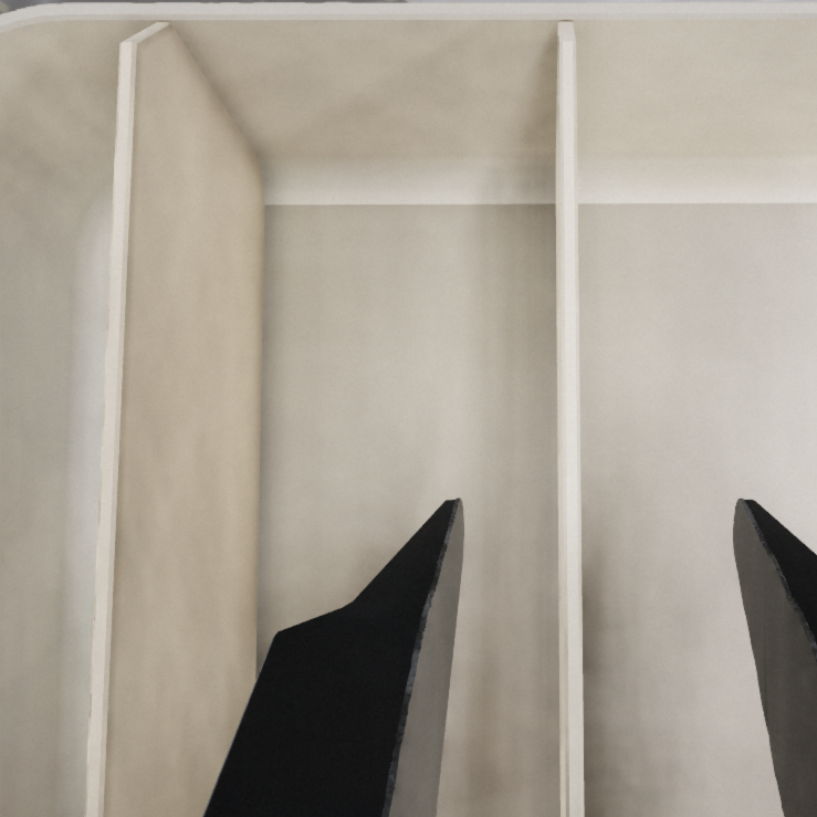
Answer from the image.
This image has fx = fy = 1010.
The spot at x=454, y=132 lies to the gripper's left.
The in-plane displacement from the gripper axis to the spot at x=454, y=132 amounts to 2.1 cm left and 3.2 cm up.
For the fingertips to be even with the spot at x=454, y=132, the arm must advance 6.2 cm.
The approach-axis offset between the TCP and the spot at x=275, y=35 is 4.0 cm.
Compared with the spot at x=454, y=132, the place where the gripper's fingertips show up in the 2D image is lower.
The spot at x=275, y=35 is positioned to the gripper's left.
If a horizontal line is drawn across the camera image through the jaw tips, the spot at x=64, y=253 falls above it.
